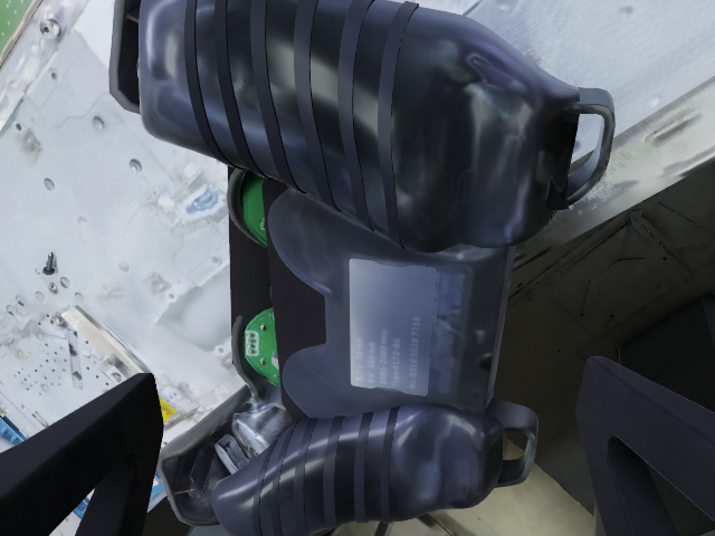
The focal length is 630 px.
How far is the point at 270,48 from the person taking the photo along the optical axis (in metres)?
0.107

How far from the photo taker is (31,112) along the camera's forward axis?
211 millimetres

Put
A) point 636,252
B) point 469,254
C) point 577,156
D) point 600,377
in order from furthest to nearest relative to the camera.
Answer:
point 636,252 → point 577,156 → point 469,254 → point 600,377

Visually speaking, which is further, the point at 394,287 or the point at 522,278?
the point at 522,278

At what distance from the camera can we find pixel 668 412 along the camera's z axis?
0.086 meters

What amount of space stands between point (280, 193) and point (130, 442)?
59 mm

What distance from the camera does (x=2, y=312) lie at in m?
0.263

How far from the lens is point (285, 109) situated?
4.43 inches

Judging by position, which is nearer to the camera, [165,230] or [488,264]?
[488,264]

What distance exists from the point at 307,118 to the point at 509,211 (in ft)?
0.141

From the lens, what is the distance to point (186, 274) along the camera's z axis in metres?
0.221

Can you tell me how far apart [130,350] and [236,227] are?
0.113 metres

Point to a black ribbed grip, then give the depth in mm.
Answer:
(385, 146), 112 mm

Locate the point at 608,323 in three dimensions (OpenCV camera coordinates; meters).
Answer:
(0.280, 0.062, 0.700)

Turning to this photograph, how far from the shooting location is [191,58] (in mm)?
103

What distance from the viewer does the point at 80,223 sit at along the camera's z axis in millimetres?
227

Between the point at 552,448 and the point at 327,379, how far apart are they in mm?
722

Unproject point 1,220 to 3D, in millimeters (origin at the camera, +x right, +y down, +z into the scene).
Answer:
(-136, -18, 239)
